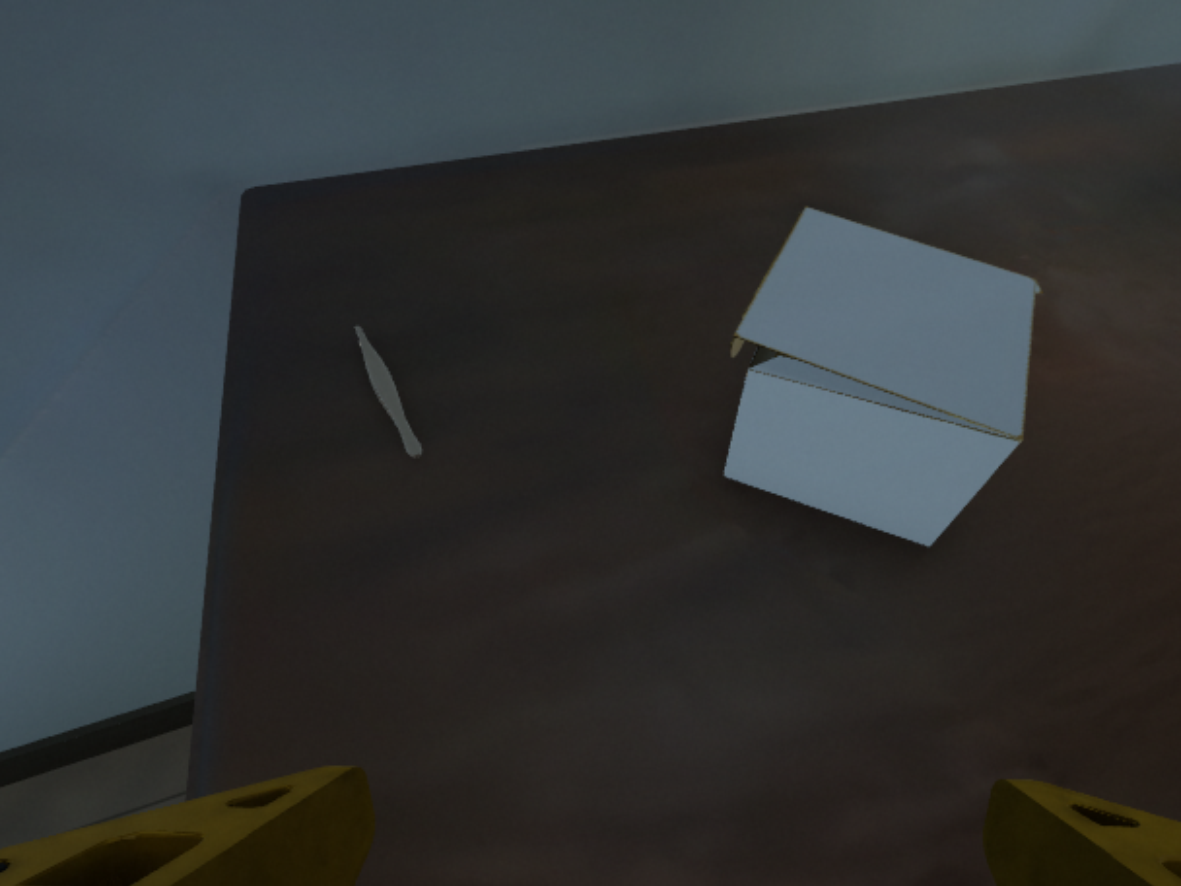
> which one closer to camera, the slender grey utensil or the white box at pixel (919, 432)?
white box
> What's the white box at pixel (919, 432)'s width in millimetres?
97
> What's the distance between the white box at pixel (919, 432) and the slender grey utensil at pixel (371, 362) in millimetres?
241
